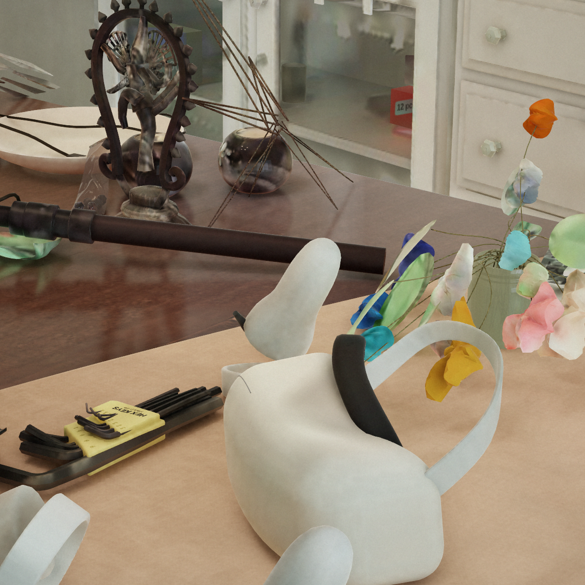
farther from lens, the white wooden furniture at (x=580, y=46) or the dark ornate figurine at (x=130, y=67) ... the white wooden furniture
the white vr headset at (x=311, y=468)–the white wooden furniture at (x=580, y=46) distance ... 2.01 m
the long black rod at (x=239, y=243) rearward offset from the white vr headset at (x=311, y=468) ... 0.56 m
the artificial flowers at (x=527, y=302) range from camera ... 1.36 m
